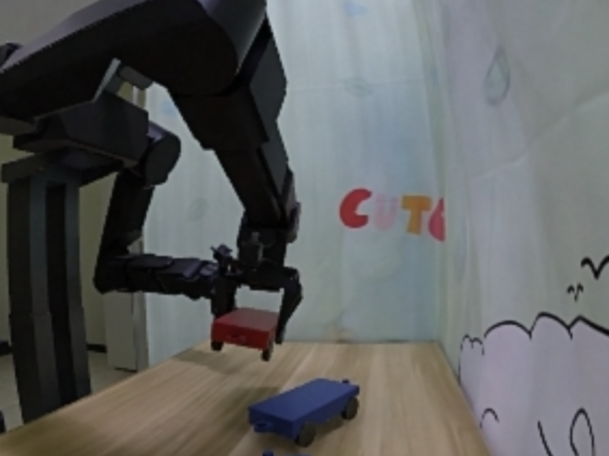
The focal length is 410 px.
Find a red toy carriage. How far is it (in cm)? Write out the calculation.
Location: (244, 332)
Opposite edges: (210, 326), (275, 337)
Size in pixels = sqrt((275 - 210)^2 + (337 - 326)^2) = 66 px
Actual size ≈ 8.0 cm
Depth = focal length * actual size / size in pixels = 410 * 8.0 / 66 = 49.7 cm
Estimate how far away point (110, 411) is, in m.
0.551
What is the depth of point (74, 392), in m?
0.722
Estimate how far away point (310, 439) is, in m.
0.446
